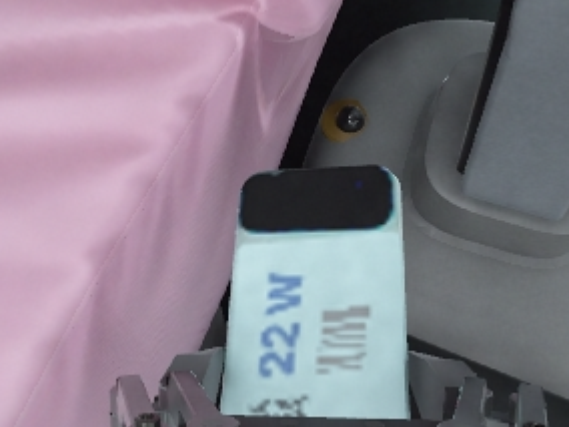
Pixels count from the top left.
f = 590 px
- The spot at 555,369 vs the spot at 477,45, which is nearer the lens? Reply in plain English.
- The spot at 555,369 is nearer the lens.
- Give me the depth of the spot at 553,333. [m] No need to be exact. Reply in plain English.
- It's 0.72 m away.
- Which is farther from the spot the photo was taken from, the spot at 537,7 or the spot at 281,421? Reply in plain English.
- The spot at 537,7 is deeper.
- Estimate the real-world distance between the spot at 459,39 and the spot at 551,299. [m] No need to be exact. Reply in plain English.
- 0.41 m
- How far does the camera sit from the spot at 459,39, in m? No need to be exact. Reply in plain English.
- It's about 0.91 m away.
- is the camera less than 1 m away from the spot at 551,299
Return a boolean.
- True
